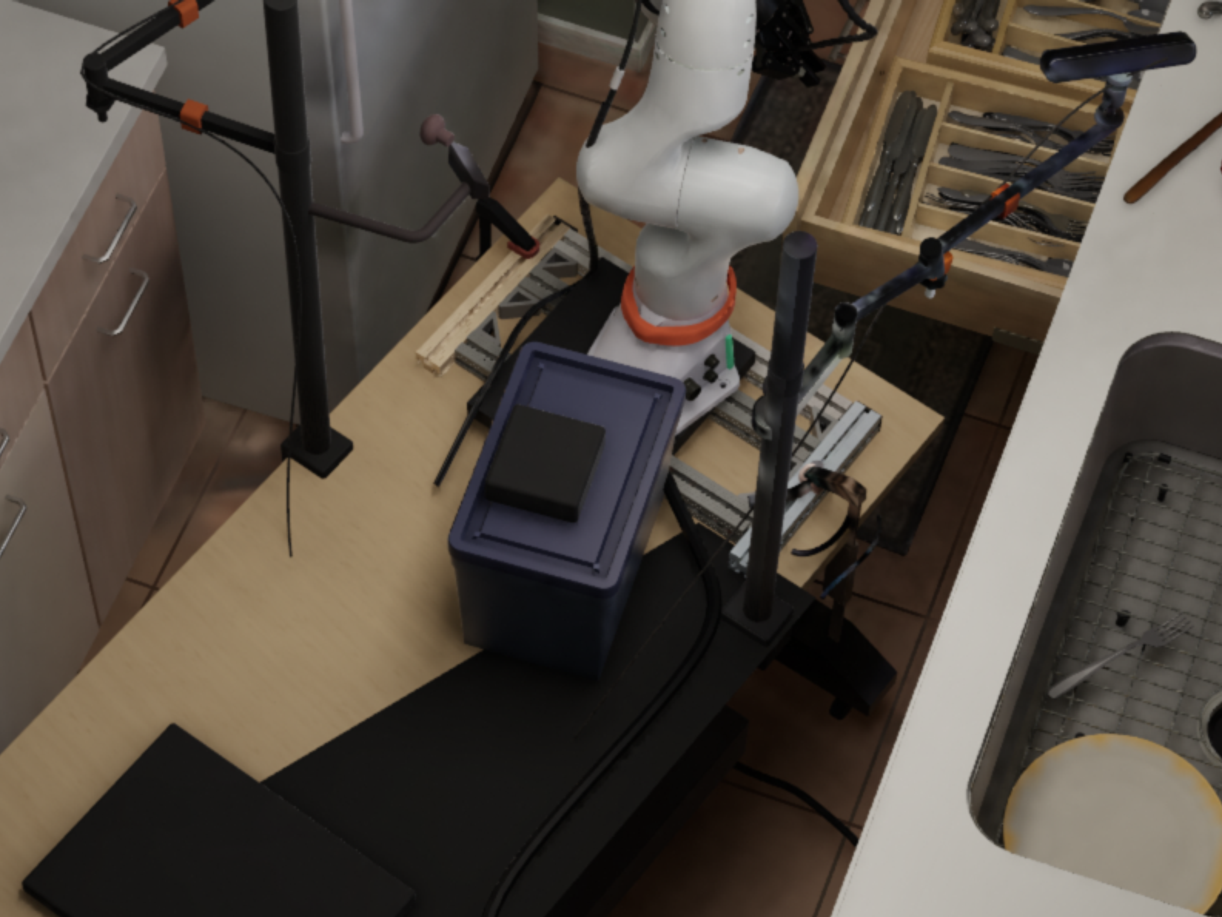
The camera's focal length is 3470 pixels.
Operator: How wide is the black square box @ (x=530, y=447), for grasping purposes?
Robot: approx. 11cm
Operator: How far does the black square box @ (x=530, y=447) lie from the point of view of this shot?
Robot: approx. 391cm
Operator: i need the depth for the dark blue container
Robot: approx. 401cm
